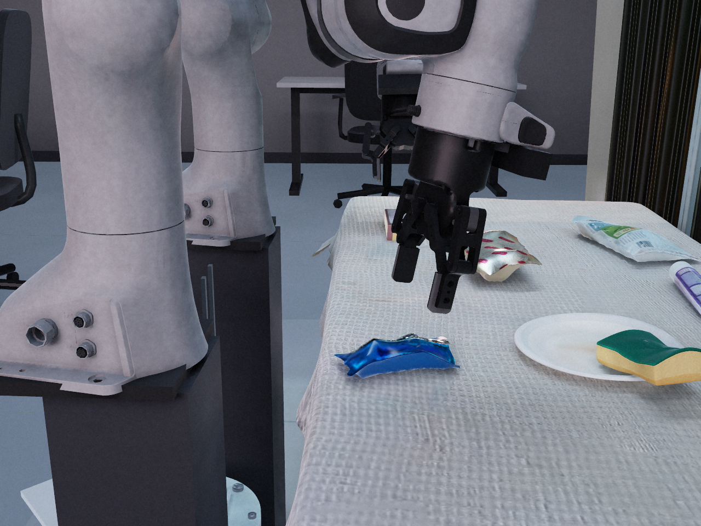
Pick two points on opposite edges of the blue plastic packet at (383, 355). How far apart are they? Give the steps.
Actual span ~ 11.2 cm
Endpoints: (342, 360), (449, 349)
Span in the image = sqrt((449 - 342)**2 + (360 - 349)**2) = 108 px
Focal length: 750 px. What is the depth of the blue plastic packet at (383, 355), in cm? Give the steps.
Depth = focal length * actual span / span in the image = 750 * 11.2 / 108 = 77.8 cm
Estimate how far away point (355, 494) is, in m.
0.547
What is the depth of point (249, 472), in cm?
130.0
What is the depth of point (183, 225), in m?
0.728
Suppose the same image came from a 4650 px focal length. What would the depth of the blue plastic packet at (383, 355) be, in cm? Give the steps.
Depth = focal length * actual span / span in the image = 4650 * 11.2 / 108 = 482.2 cm
